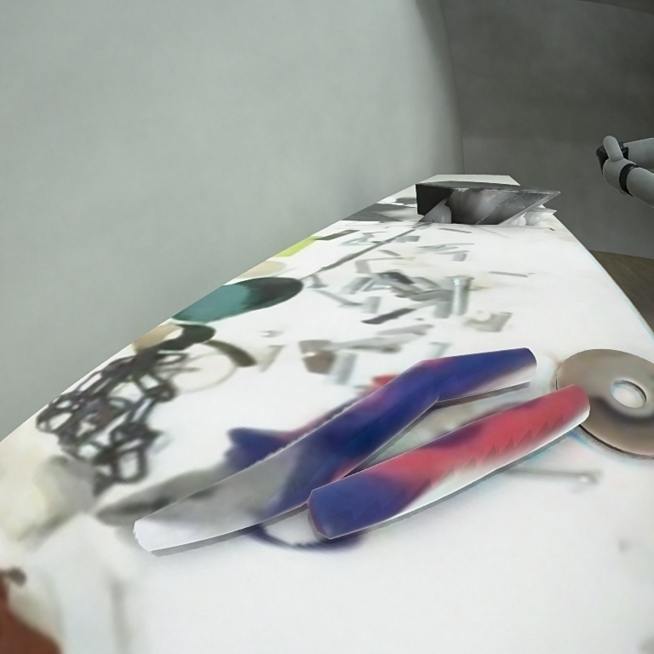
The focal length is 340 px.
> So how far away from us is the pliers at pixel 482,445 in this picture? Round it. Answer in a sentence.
The range from the camera to the pliers at pixel 482,445 is 4 in.
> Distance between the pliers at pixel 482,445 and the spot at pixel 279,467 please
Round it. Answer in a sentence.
Measured in 3D, the distance from the pliers at pixel 482,445 to the spot at pixel 279,467 is 3 in.
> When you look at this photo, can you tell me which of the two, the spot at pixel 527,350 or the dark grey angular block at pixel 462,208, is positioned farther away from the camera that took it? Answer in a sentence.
Of the spot at pixel 527,350 and the dark grey angular block at pixel 462,208, the more remote from the camera is the dark grey angular block at pixel 462,208.
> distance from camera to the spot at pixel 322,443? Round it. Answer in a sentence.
In camera coordinates, the spot at pixel 322,443 has a depth of 4 in.
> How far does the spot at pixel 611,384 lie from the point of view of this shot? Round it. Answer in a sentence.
The estimated depth of the spot at pixel 611,384 from the camera is 5 in.
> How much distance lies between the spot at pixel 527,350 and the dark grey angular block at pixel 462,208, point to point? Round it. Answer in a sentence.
The straight-line distance between the spot at pixel 527,350 and the dark grey angular block at pixel 462,208 is 14 in.
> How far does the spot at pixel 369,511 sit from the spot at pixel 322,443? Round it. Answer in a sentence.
The vector from the spot at pixel 322,443 to the spot at pixel 369,511 has a length of 1 in.
